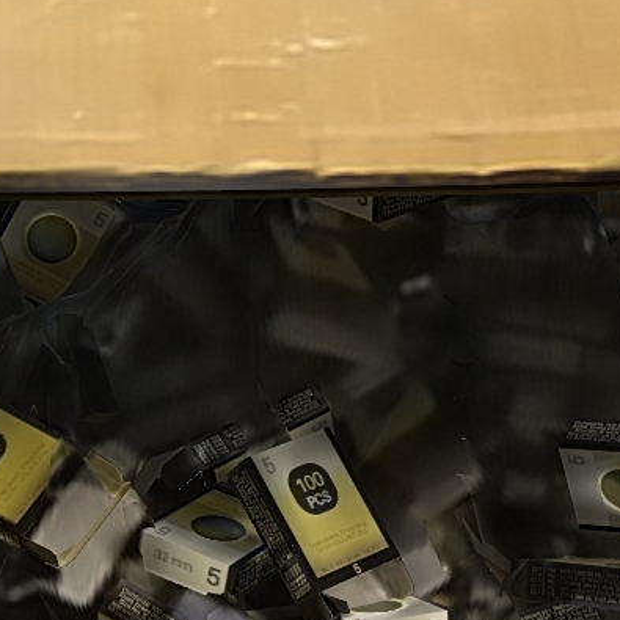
Q: Which has the lower depth value, pixel x=542, y=352 or pixel x=459, y=129?
A: pixel x=459, y=129
Q: How far does the camera sit from pixel x=485, y=204?
A: about 104.1 cm
Q: What's the distance to pixel x=291, y=207 from the camera position?
A: about 103.8 cm
Q: i need the depth for pixel x=0, y=594
A: about 97.0 cm
Q: Camera distance of pixel x=565, y=556?
A: about 101.2 cm
Q: Let me know the depth of pixel x=570, y=609.
A: about 100.0 cm
